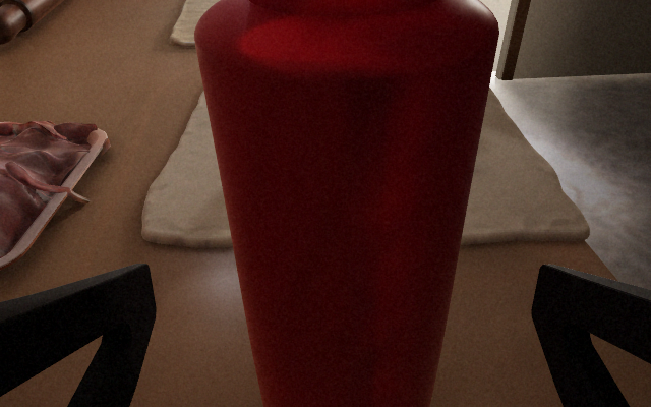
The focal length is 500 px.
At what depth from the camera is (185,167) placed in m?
0.432

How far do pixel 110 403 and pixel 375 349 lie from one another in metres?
0.056

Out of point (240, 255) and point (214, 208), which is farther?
point (214, 208)

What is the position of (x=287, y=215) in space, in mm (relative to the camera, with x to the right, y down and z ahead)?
(-7, 2, 93)

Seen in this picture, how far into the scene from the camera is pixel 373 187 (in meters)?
0.087

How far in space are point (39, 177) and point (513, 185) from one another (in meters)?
0.387

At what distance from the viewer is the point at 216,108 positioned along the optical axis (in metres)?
0.092

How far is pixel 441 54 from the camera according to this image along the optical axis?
0.255 ft

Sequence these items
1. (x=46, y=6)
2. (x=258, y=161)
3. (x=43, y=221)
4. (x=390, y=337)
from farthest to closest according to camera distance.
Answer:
(x=46, y=6)
(x=43, y=221)
(x=390, y=337)
(x=258, y=161)

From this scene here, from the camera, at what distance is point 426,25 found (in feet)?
0.262

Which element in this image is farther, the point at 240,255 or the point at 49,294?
the point at 240,255

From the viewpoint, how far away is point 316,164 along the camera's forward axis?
0.084m

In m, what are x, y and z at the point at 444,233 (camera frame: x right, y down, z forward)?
(0.025, 0.006, 0.103)

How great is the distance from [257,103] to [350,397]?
0.261 feet

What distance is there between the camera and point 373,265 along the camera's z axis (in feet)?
0.322

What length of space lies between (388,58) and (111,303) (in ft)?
0.219

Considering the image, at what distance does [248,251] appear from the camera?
0.108 metres
